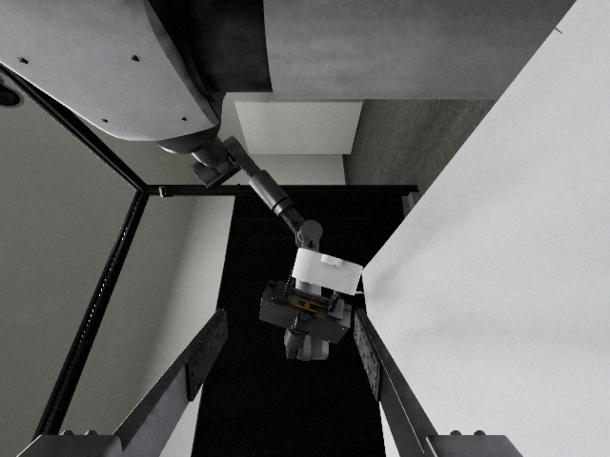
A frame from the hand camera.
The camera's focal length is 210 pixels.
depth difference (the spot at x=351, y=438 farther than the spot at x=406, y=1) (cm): 84.0
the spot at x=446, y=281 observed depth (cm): 27.7
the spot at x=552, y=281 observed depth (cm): 15.8
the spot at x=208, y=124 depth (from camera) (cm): 39.8
